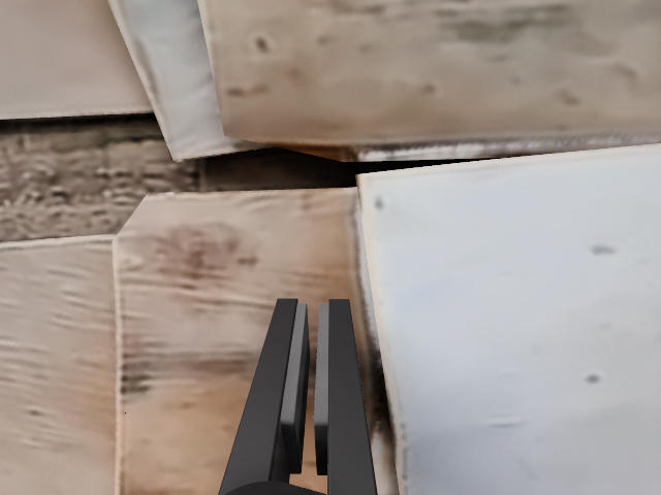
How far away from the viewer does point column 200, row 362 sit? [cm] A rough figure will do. 11 cm
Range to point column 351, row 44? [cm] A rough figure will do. 9 cm
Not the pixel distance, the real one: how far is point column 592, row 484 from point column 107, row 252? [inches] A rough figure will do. 8 in
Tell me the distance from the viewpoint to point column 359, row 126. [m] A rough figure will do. 0.10 m
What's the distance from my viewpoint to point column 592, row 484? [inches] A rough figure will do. 4 in
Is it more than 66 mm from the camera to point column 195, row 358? Yes
